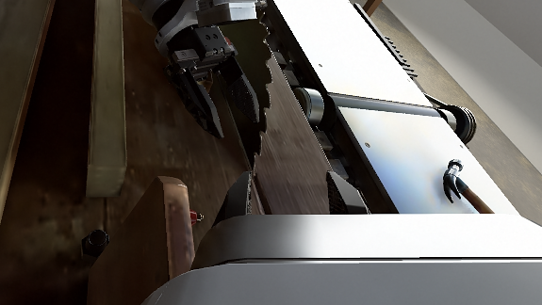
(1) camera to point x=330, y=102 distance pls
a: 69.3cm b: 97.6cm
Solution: a
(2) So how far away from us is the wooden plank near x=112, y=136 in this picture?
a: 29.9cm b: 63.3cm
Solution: a
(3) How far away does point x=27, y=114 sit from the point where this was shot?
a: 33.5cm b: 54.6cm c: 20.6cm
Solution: a
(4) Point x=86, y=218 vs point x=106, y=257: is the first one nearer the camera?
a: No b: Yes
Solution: a
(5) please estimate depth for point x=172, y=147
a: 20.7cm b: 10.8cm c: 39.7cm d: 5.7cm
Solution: c
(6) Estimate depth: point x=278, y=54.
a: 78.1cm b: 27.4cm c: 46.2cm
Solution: a
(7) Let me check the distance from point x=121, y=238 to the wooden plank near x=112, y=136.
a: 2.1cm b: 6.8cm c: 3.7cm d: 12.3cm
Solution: d
